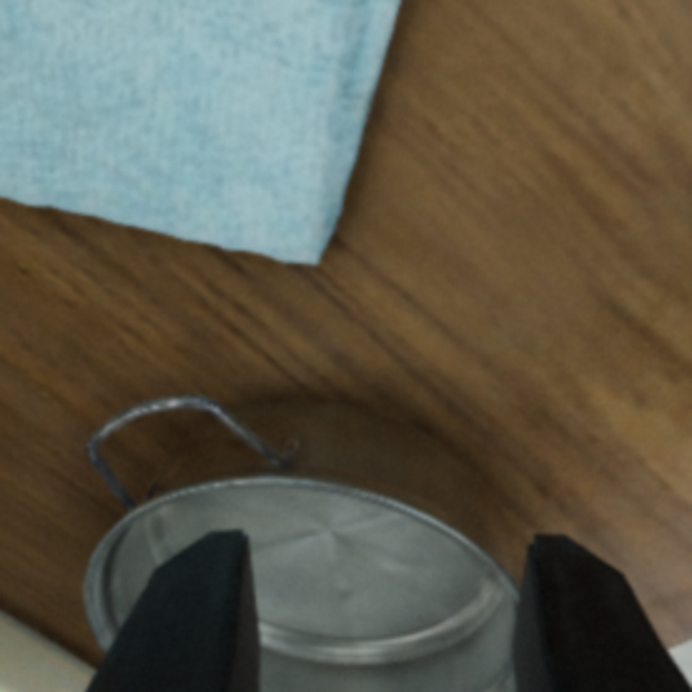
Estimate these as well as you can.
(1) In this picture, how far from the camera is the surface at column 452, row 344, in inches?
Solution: Maybe 7.8 in.
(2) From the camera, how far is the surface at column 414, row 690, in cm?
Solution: The depth is 24.6 cm.
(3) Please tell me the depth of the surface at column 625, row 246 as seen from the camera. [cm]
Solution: It's about 17.8 cm away.
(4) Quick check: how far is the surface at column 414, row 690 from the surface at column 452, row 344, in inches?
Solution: Around 3.9 in, point to point.
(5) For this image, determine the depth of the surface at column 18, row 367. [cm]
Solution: Close to 21.9 cm.
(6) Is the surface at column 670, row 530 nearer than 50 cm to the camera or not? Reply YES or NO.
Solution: YES
